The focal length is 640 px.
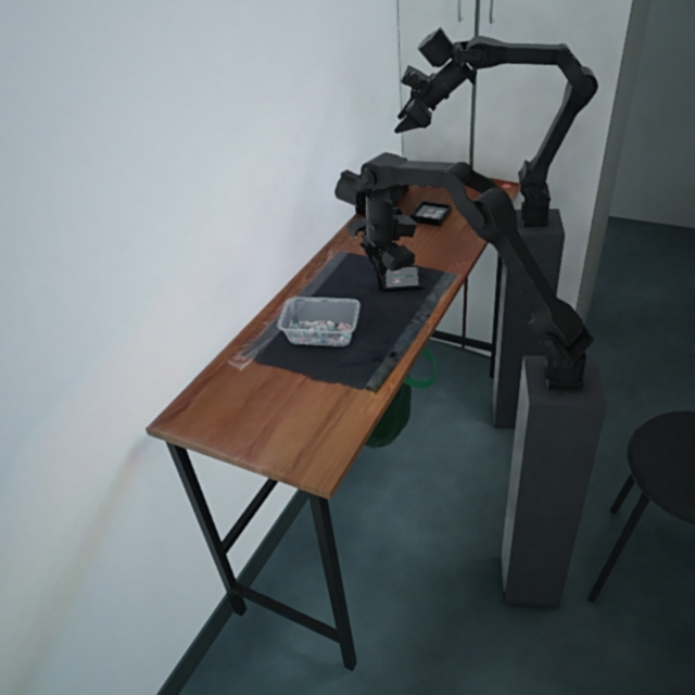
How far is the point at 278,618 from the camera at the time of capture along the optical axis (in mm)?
1706

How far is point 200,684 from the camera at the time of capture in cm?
159.3

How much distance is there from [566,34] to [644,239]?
161.1 cm

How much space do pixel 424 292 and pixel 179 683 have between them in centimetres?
112.2

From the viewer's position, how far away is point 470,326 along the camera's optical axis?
7.665ft

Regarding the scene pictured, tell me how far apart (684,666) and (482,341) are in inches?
44.39

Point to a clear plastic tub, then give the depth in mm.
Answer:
[305, 311], 1449 mm

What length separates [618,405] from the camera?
2.176m

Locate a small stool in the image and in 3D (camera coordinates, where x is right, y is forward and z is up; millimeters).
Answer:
(665, 449), at (718, 1449, -229)

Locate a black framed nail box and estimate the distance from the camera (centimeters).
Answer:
(419, 214), 177.9 centimeters

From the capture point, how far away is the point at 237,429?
1.226m

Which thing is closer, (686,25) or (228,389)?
(228,389)

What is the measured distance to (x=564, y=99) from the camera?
151.3cm

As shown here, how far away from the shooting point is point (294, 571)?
1.808 m

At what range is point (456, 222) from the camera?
5.747ft

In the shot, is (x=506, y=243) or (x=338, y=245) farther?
(x=338, y=245)

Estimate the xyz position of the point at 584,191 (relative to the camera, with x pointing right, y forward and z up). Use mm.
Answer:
(665, 1798, 437)

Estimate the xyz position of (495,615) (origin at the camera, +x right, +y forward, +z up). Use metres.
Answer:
(0.383, 1.659, -0.692)

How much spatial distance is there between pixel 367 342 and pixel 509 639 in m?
0.855

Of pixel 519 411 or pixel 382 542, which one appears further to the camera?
pixel 382 542
